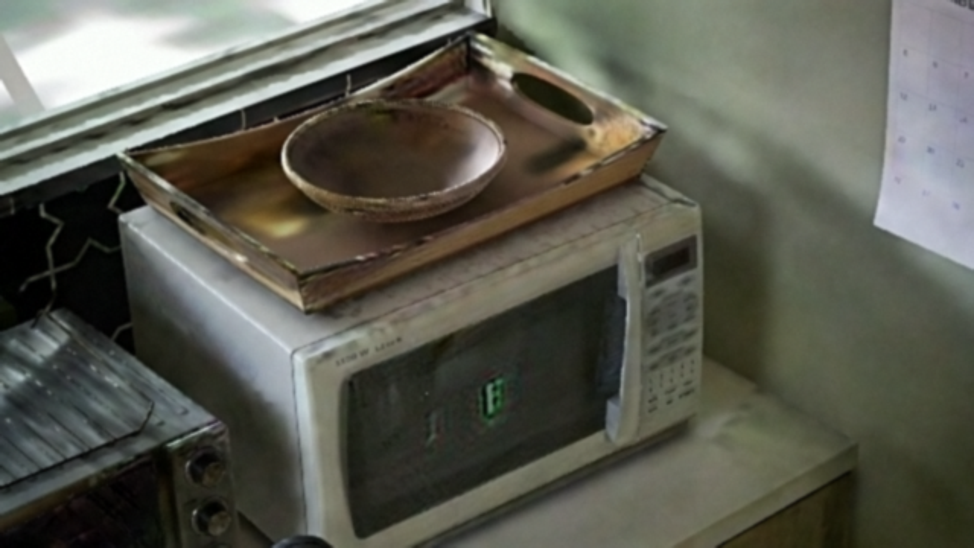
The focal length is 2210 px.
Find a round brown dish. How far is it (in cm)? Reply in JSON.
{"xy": [362, 148], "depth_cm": 251.5}
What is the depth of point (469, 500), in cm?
240.4
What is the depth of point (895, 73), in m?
2.284
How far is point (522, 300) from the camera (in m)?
2.335
